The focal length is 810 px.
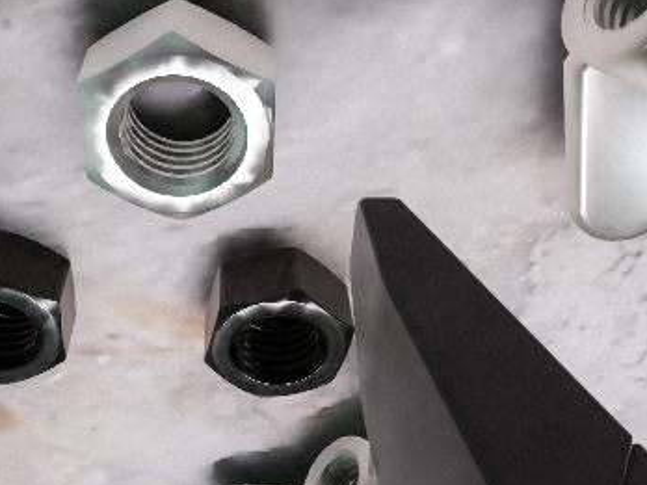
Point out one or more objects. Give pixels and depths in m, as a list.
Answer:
- silver nut (237, 155): 0.099 m

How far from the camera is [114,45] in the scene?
0.307 feet

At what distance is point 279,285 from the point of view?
117mm

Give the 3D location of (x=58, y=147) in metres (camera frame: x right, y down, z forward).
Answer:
(-0.037, -0.013, 0.109)

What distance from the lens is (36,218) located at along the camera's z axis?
116mm

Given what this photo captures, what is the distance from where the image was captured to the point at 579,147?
0.329 feet

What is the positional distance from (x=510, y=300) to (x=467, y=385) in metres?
0.080

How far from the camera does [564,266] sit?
132mm

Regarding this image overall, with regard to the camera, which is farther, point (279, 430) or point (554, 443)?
point (279, 430)

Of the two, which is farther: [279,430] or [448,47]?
[279,430]

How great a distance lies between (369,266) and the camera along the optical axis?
0.247ft

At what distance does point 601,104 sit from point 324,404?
2.95 inches

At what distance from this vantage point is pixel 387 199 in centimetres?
8.0

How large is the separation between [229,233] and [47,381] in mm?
46

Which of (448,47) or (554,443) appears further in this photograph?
(448,47)

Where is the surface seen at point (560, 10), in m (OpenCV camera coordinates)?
(0.030, -0.030, 0.104)

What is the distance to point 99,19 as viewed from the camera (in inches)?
3.86
